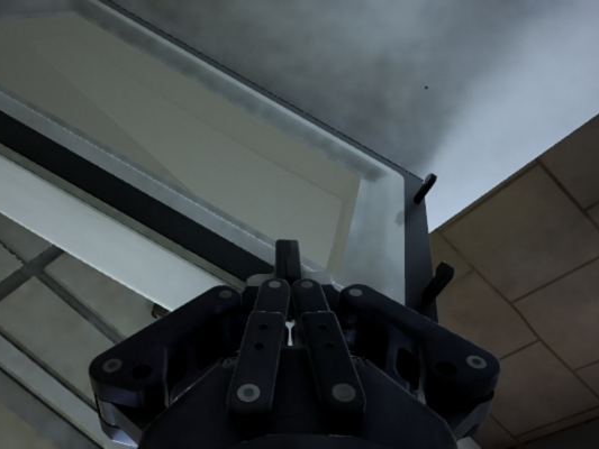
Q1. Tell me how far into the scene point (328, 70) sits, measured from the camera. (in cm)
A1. 45.3

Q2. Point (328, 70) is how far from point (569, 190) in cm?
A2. 100.5

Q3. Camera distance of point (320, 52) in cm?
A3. 44.6

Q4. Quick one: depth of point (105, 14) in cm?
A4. 41.0

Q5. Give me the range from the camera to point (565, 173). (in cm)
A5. 117.7

